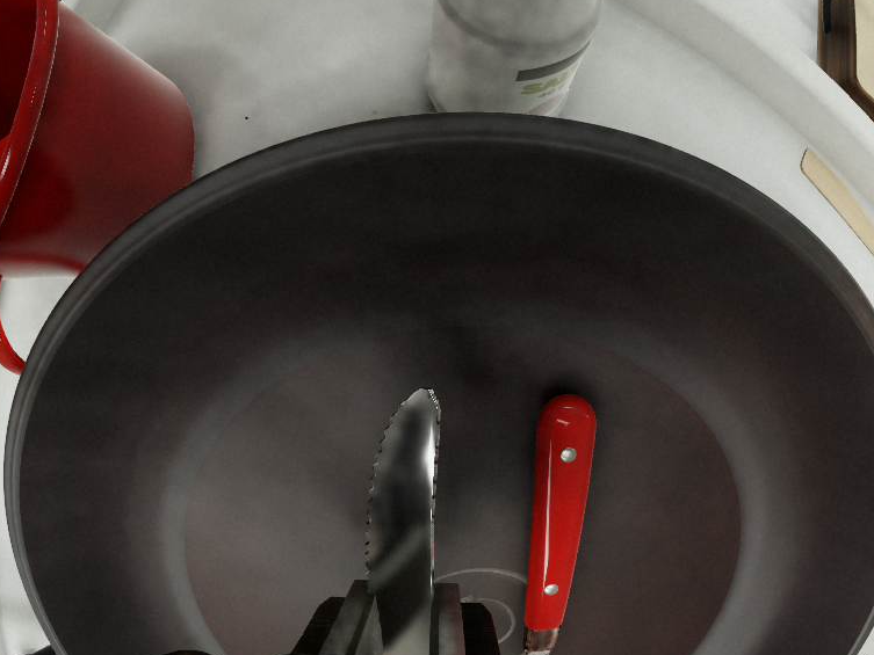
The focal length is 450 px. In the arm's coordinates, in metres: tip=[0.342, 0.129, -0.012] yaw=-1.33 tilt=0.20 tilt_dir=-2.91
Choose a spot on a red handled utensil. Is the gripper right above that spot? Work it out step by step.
Red handled utensil: pixel (556, 442)
Spot straight below the gripper: (415, 536)
Gap right in the picture ≈ 0.041 m
Gap up in the picture ≈ 0.038 m
Picture right, in the arm's axes = (cos(yaw), sin(yaw)) = (cos(-1.33), sin(-1.33)) = (0.238, -0.971)
Picture up, in the arm's axes = (-sin(yaw), cos(yaw)) = (0.971, 0.238)
Move = gap right × picture right + gap up × picture up = 0.041 × (0.238, -0.971) + 0.038 × (0.971, 0.238) = (0.047, -0.031) m
Target = tip + move = (0.342, 0.129) + (0.047, -0.031) = (0.389, 0.098) m
Distance to move = √(0.047² + (-0.031)²) = 0.056 m
Lined up (within 0.02 m)? 0.056 ≥ 0.02, so no
